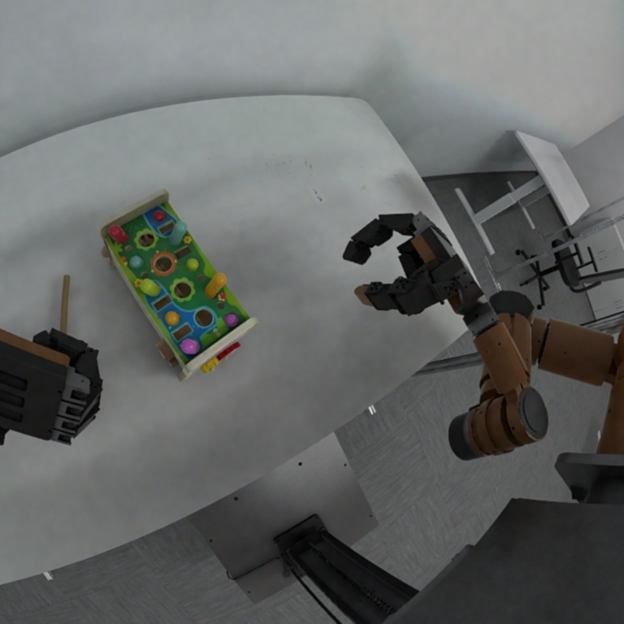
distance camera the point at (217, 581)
97.6cm
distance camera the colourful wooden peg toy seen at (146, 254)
38.5cm
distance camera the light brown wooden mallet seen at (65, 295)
37.8cm
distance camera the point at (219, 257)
54.8cm
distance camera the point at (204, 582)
95.1cm
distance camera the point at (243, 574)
71.8cm
